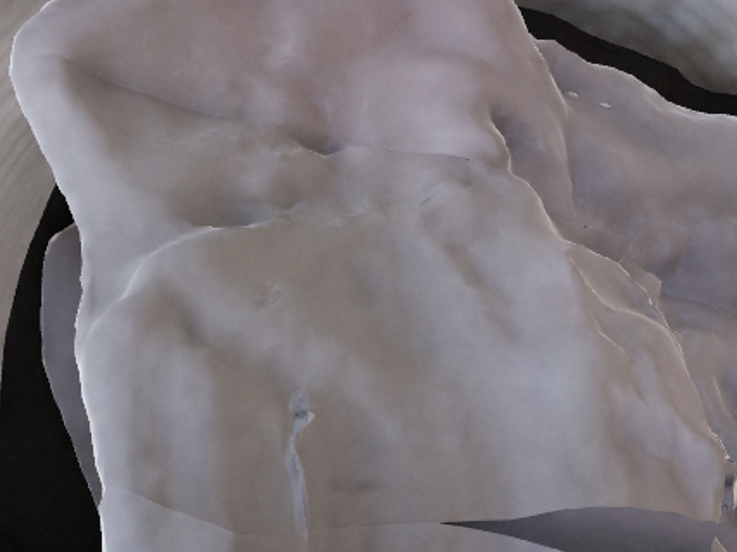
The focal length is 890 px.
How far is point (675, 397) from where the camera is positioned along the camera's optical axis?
0.519ft

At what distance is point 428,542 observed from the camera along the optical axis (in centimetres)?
13.3

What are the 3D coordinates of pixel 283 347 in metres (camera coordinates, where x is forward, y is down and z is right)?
(0.143, 0.012, -0.014)

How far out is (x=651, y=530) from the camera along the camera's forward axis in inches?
5.93

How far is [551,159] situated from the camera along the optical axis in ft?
0.69

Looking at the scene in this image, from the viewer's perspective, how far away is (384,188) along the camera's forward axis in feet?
0.60

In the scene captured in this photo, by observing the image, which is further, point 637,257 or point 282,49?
point 637,257

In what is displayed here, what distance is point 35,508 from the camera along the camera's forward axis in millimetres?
307

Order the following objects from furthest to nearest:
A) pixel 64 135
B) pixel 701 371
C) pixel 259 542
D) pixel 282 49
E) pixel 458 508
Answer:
pixel 701 371
pixel 282 49
pixel 64 135
pixel 458 508
pixel 259 542

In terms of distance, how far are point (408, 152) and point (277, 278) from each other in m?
0.05

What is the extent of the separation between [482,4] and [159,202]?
0.10 m

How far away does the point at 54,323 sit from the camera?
267 mm

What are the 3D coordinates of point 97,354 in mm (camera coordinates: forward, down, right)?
(133, 12, -41)

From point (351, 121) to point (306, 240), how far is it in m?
0.04

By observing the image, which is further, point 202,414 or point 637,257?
point 637,257

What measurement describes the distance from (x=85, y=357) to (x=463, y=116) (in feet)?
0.32

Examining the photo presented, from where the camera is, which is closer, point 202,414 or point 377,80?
point 202,414

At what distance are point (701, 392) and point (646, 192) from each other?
0.171ft

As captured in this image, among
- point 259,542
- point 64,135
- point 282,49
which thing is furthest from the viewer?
point 282,49

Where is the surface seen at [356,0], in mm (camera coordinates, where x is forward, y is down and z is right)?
(205, -62, -3)

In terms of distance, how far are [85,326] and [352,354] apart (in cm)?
4.3

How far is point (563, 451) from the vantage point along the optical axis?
14.6 cm

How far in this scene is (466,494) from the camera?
13.9cm
